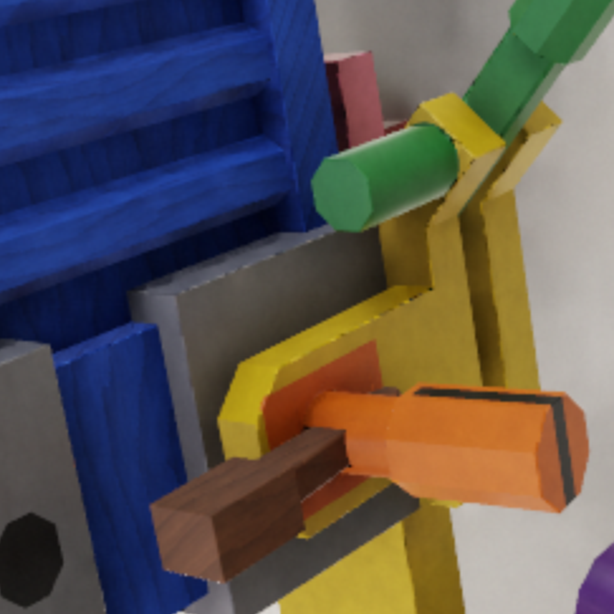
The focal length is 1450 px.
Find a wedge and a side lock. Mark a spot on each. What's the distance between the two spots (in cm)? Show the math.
Wedge: at (261, 496), depth ~ 23.8 cm
Side lock: at (499, 456), depth ~ 24.2 cm
Difference in the image plane ~ 4.0 cm
Depth difference = 24.2 - 23.8 = 0.4 cm
Distance = sqrt(difference in the image plane**2 + depth difference**2) = sqrt(4.0**2 + 0.4**2) = 4.0 cm
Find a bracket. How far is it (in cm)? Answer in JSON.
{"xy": [430, 329], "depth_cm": 29.7}
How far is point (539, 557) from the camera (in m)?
0.449
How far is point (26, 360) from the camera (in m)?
0.235
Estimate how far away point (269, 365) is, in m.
0.264
